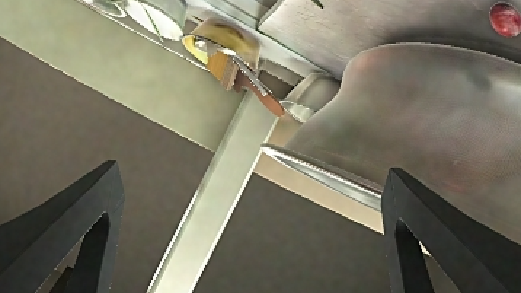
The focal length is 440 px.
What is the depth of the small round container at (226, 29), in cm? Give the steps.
Real size ≈ 14.9 cm
Edge pixels: (186, 34), (260, 53)
Size in the image = √((260 − 186)² + (53 − 34)²) = 76 px
Distance = focal length × real size / size in the image = 440 × 14.9 / 76 = 86.3 cm
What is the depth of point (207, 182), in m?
0.903
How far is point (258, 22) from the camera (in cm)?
80.0
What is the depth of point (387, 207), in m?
0.116
